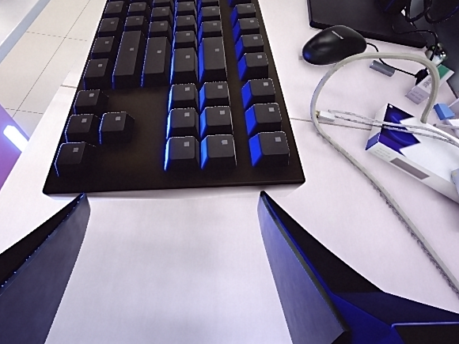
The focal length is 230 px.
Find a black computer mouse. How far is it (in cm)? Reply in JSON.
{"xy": [335, 47], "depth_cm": 34.2}
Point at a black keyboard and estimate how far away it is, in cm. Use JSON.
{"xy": [185, 126], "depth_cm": 11.9}
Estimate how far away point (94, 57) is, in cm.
15.5
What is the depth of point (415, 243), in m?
0.24
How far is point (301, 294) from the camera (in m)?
0.08
